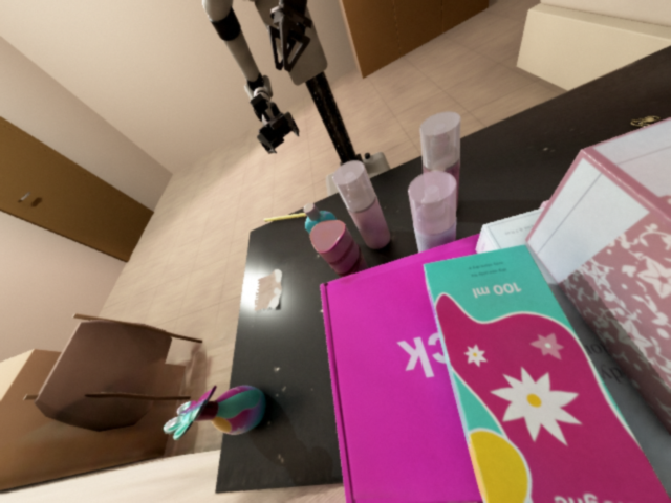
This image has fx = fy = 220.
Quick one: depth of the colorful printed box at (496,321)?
About 5.1 in.
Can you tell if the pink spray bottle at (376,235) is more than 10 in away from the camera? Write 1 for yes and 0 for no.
1
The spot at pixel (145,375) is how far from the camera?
About 49.2 in.
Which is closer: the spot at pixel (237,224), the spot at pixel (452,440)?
The spot at pixel (452,440).
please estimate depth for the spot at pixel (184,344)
About 65.3 in.
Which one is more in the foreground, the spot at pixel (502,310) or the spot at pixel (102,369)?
The spot at pixel (502,310).
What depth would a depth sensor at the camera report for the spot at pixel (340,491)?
About 10.0 in.
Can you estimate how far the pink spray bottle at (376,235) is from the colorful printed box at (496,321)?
About 10.8 in.
